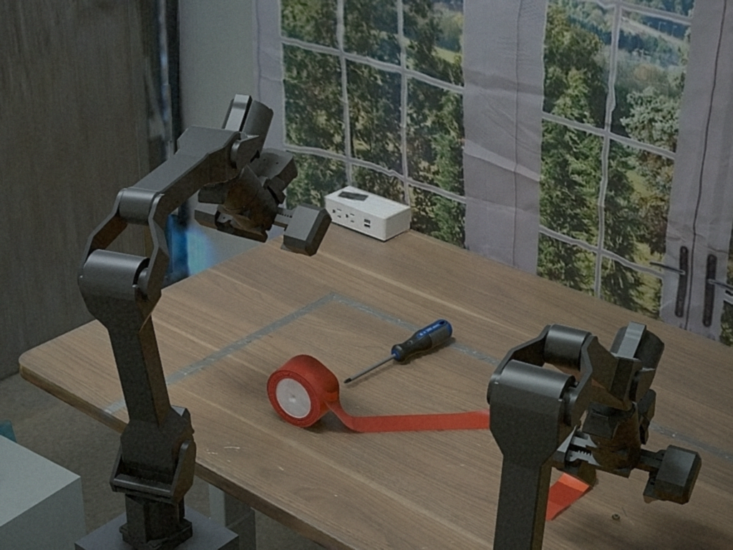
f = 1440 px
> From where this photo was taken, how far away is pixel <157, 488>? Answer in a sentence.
That's 5.5 feet.
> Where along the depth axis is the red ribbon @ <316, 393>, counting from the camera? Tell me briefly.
About 6.3 feet from the camera.
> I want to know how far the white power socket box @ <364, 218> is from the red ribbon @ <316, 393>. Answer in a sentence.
It's about 2.0 feet.
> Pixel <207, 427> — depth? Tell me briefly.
Roughly 6.4 feet from the viewpoint.
